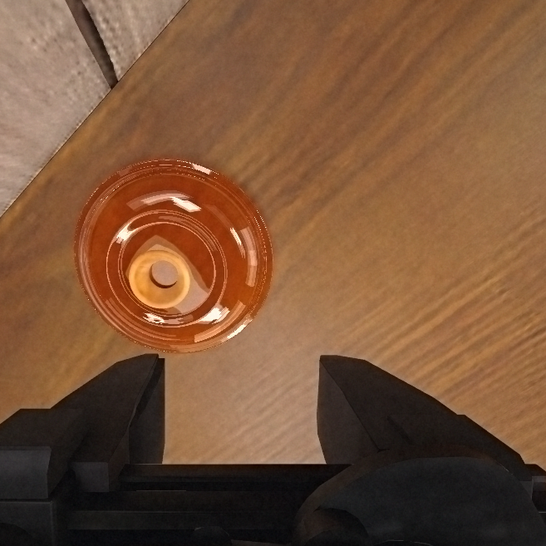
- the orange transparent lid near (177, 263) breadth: 8.7 cm.
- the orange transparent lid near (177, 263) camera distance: 13.5 cm.
